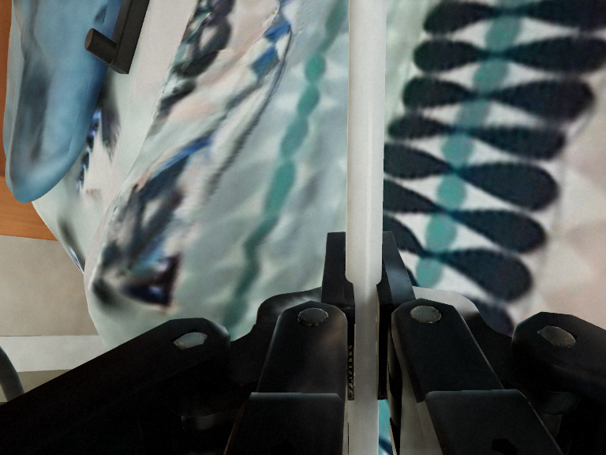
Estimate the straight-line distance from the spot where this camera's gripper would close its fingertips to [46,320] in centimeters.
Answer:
133.3

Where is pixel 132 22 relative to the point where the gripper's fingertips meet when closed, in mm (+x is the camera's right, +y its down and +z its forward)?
(-218, -257, 457)

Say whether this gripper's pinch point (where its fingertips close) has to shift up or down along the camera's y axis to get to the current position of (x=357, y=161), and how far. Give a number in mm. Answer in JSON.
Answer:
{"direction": "up", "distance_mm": 23}

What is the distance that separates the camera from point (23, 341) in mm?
1221

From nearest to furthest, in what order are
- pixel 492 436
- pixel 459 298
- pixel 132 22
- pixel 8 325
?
pixel 492 436
pixel 459 298
pixel 132 22
pixel 8 325

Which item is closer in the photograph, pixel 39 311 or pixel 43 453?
pixel 43 453

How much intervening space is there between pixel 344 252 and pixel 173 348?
0.046 metres

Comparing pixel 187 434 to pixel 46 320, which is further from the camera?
pixel 46 320

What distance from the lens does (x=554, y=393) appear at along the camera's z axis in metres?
0.064

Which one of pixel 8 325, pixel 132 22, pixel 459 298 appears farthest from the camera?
pixel 8 325

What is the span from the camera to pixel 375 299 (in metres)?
0.090

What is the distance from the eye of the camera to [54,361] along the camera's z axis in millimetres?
1272

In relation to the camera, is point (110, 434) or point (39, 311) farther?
point (39, 311)

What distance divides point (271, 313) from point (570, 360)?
0.163 feet

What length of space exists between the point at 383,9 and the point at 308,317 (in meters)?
0.059

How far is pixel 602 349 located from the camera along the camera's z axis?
0.209ft

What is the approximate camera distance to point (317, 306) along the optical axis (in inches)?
3.09

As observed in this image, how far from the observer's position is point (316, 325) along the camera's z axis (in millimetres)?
74

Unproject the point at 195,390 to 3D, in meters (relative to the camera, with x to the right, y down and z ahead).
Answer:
(-0.015, 0.024, 0.069)

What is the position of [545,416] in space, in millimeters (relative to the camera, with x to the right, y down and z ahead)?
(37, 29, 68)

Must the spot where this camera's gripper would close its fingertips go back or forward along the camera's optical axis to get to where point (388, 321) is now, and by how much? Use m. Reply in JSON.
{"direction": "back", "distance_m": 0.037}

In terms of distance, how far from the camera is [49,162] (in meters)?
0.657

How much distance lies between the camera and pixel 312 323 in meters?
0.074

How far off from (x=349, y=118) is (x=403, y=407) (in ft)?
0.173

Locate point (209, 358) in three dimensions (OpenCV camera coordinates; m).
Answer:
(-0.013, 0.019, 0.068)

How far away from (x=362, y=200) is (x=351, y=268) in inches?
0.53

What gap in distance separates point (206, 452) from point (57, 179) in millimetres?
707
